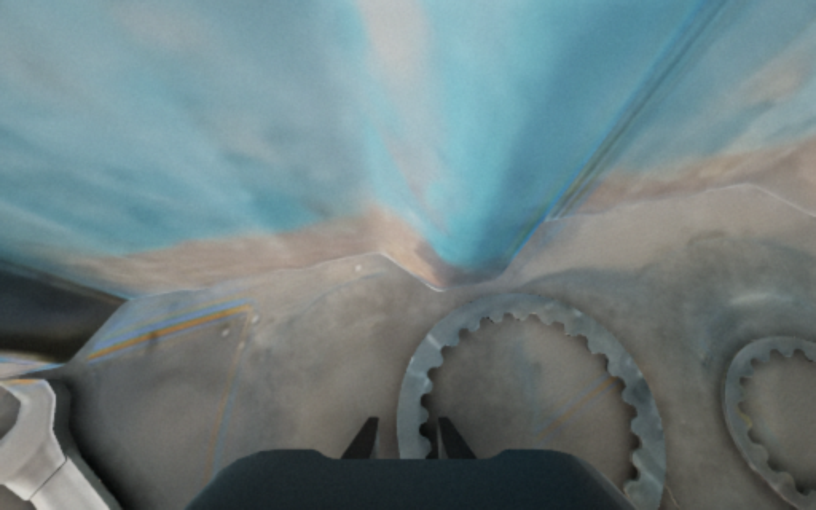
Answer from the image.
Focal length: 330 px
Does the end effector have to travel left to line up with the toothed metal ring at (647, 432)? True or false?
False

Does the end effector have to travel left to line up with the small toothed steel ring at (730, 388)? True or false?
False

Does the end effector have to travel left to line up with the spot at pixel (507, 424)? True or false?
False

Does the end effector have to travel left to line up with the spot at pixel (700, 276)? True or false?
False

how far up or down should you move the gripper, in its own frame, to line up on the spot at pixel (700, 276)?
4.7 cm up

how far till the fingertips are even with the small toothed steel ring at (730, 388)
1.8 cm

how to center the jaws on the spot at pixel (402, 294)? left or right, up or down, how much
0.3 cm left, 3.9 cm up

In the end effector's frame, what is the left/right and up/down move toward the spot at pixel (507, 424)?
4.5 cm right, 1.0 cm down

